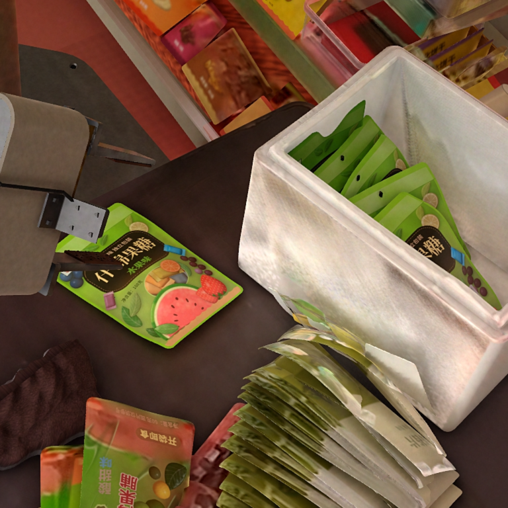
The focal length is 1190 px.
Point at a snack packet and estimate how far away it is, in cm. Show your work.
Pixel: (402, 376)
Endpoints: (283, 295), (424, 389)
Span in the image = √((424 − 283)² + (389 − 295)²) = 169 px
True span ≈ 15.4 cm
Depth = focal length × true span ÷ span in the image = 1190 × 15.4 ÷ 169 = 108.4 cm
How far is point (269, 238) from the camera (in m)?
1.12
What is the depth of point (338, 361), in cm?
114.4
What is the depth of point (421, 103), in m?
1.16
